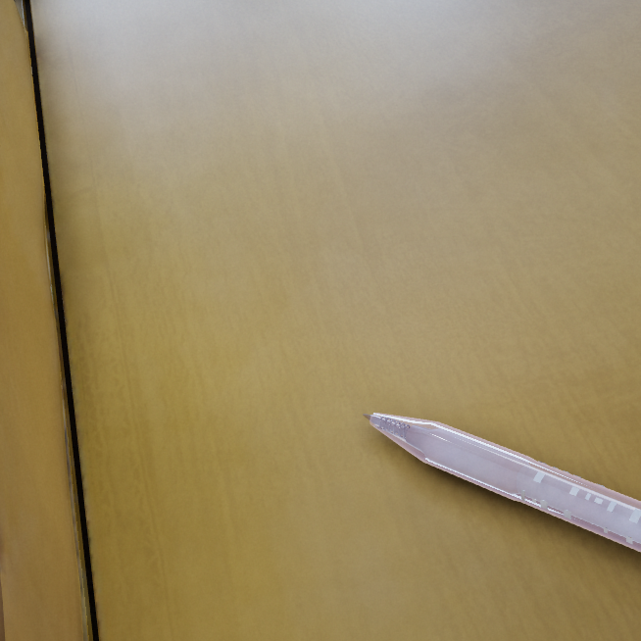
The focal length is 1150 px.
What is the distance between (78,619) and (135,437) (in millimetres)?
66

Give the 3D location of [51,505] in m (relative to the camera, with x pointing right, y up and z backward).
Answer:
(-0.065, -0.044, -0.275)

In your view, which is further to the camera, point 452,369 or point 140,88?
point 140,88

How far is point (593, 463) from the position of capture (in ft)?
0.934

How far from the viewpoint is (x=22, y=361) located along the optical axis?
10.98 inches

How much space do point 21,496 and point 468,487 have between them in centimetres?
11.1

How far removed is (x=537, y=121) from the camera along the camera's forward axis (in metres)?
0.401

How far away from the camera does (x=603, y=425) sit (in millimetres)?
293

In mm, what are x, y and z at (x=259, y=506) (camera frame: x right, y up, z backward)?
(-16, -48, -299)

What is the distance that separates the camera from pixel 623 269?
1.099 ft

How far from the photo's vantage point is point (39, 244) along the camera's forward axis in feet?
1.272

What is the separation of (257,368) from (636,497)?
11.7 cm

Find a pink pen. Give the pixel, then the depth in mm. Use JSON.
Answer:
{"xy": [527, 486], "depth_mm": 270}

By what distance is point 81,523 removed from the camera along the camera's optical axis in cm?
31.3

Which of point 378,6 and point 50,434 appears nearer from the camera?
point 50,434

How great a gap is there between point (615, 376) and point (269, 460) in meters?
0.095

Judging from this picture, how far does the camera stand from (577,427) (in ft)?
0.966

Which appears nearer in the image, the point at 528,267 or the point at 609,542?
the point at 609,542
